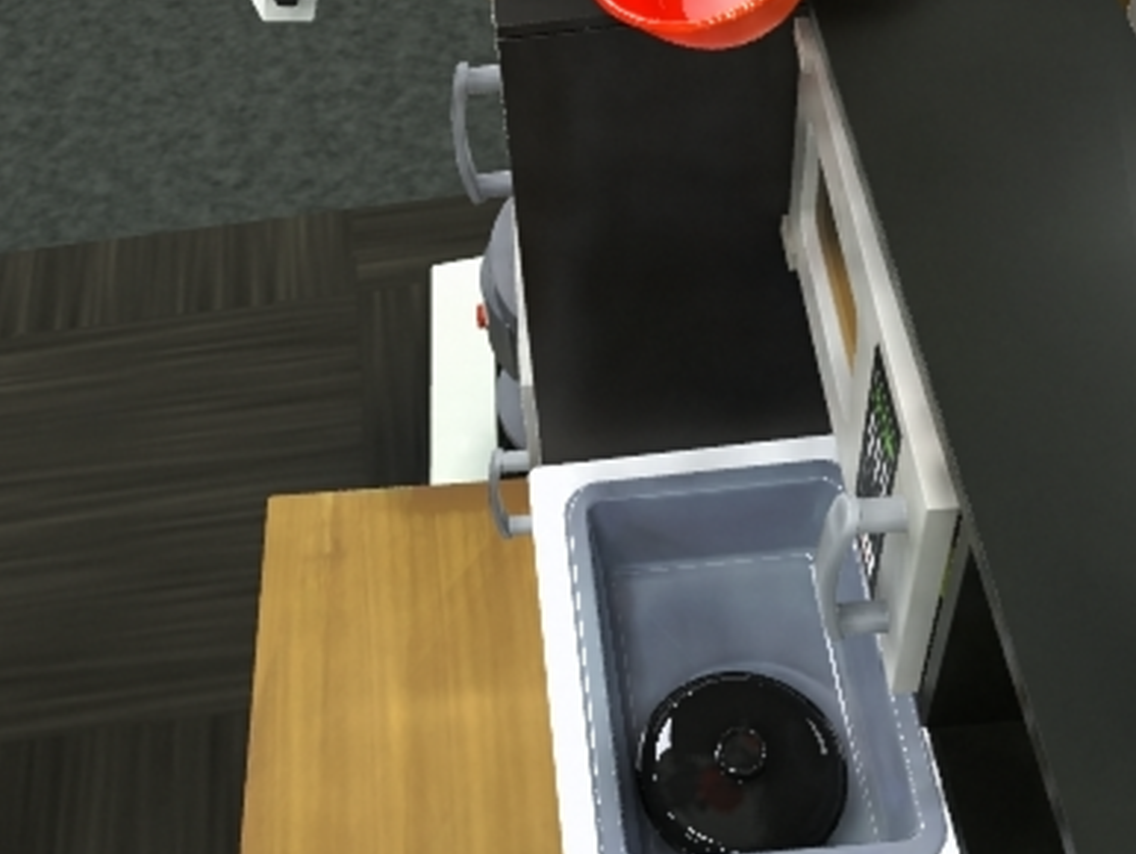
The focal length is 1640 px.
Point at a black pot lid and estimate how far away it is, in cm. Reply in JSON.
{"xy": [760, 787], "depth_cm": 94.1}
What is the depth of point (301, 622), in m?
1.569
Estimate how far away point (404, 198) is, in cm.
242.6
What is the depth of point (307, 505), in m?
1.659
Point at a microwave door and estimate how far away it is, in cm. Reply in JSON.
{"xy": [834, 275], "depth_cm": 79.5}
